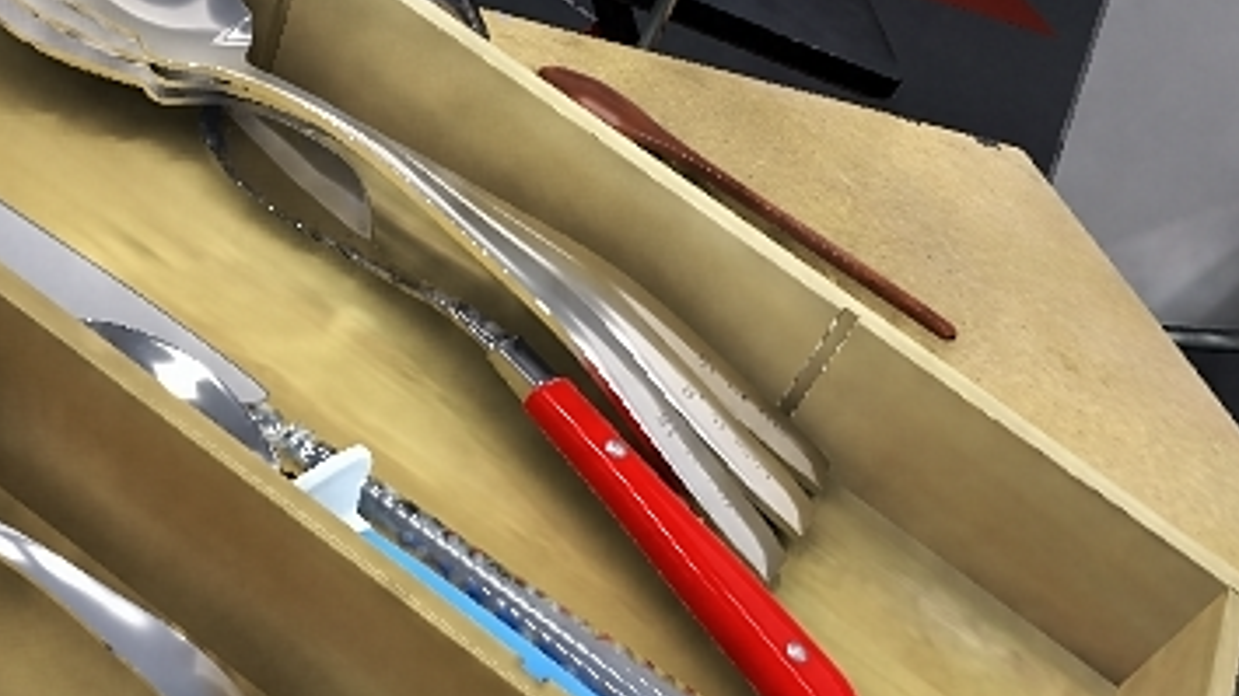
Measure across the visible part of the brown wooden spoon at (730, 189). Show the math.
Physical size ≈ 22.6 cm
Edges: (552, 66), (949, 342)
Size in the image = √((949 - 552)² + (342 - 66)²) = 484 px
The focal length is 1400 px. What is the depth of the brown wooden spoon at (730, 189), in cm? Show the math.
Depth = focal length · physical size / size in the image = 1400 · 22.6 / 484 = 65.4 cm
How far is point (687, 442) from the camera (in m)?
0.28
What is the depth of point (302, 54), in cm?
33.0
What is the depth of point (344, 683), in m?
0.20
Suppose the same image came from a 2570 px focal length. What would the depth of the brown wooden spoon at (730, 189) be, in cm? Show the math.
Depth = focal length · physical size / size in the image = 2570 · 22.6 / 484 = 120.0 cm
